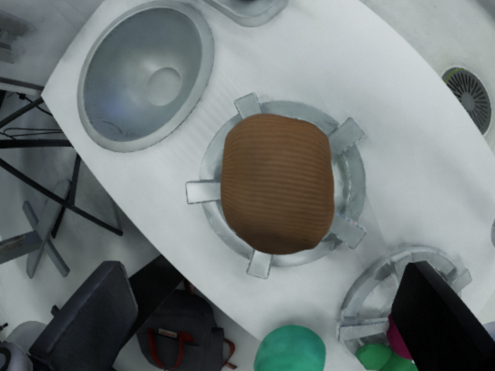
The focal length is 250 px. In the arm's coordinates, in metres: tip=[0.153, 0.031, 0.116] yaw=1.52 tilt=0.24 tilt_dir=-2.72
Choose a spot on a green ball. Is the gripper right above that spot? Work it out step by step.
Green ball: at (297, 351)
Where the gripper would land: (276, 234)
Gap right in the picture: about 0.016 m
Gap up in the picture: about -0.102 m
Picture right, in the arm's axes = (cos(yaw), sin(yaw)) = (cos(1.52), sin(1.52)) = (0.051, 0.999)
Picture up, in the arm's axes = (-sin(yaw), cos(yaw)) = (-0.999, 0.051)
Move = gap right * picture right + gap up * picture up = 0.016 * (0.051, 0.999) + (-0.102) * (-0.999, 0.051) = (0.103, 0.011) m
Target = tip + move = (0.153, 0.031) + (0.103, 0.011) = (0.256, 0.042) m
Distance to move = sqrt(0.103^2 + 0.011^2) = 0.104 m
Lined up (within 0.02 m)? 0.104 >= 0.02, so no
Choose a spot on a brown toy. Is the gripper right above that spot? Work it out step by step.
Brown toy: at (267, 165)
Where the gripper would land: (276, 234)
Gap right in the picture: about -0.004 m
Gap up in the picture: about 0.033 m
Picture right, in the arm's axes = (cos(yaw), sin(yaw)) = (cos(1.52), sin(1.52)) = (0.051, 0.999)
Picture up, in the arm's axes = (-sin(yaw), cos(yaw)) = (-0.999, 0.051)
Move = gap right * picture right + gap up * picture up = -0.004 * (0.051, 0.999) + 0.033 * (-0.999, 0.051) = (-0.033, -0.002) m
Target = tip + move = (0.153, 0.031) + (-0.033, -0.002) = (0.120, 0.029) m
Distance to move = sqrt((-0.033)^2 + (-0.002)^2) = 0.033 m
Lined up (within 0.02 m)? 0.033 >= 0.02, so no
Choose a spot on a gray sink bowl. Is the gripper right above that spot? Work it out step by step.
Gray sink bowl: at (149, 60)
Where the gripper would land: (276, 234)
Gap right in the picture: about -0.159 m
Gap up in the picture: about 0.166 m
Picture right, in the arm's axes = (cos(yaw), sin(yaw)) = (cos(1.52), sin(1.52)) = (0.051, 0.999)
Picture up, in the arm's axes = (-sin(yaw), cos(yaw)) = (-0.999, 0.051)
Move = gap right * picture right + gap up * picture up = -0.159 * (0.051, 0.999) + 0.166 * (-0.999, 0.051) = (-0.174, -0.150) m
Target = tip + move = (0.153, 0.031) + (-0.174, -0.150) = (-0.021, -0.119) m
Distance to move = sqrt((-0.174)^2 + (-0.150)^2) = 0.230 m
Lined up (within 0.02 m)? 0.230 >= 0.02, so no
